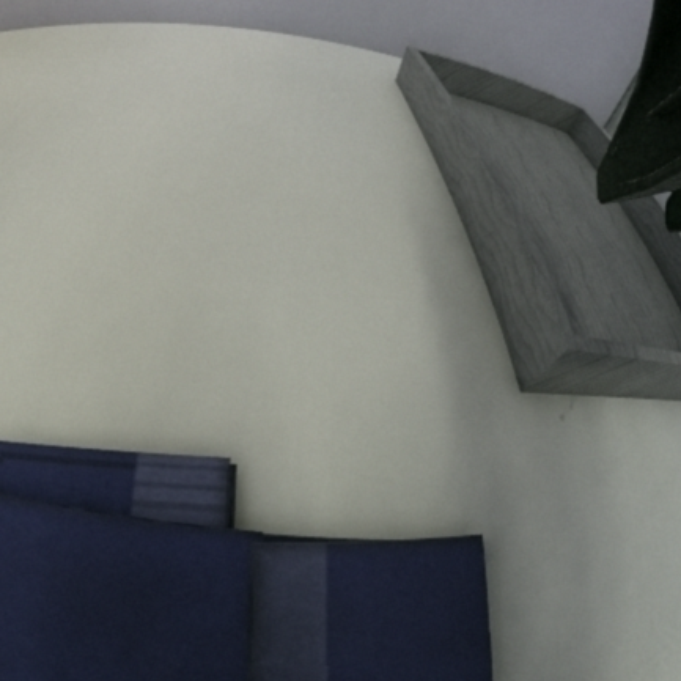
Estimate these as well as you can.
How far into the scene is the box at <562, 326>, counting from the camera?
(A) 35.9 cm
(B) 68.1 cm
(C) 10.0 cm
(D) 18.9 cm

(D) 18.9 cm

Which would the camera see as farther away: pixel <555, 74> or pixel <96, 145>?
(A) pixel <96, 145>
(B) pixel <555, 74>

(B) pixel <555, 74>

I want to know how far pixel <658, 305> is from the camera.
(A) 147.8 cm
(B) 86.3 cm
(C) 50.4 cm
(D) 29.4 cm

(D) 29.4 cm

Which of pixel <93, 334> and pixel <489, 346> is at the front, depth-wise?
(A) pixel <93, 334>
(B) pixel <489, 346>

(A) pixel <93, 334>

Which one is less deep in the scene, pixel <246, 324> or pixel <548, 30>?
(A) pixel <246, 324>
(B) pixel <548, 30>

(A) pixel <246, 324>

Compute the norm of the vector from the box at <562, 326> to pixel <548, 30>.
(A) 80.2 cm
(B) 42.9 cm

(B) 42.9 cm

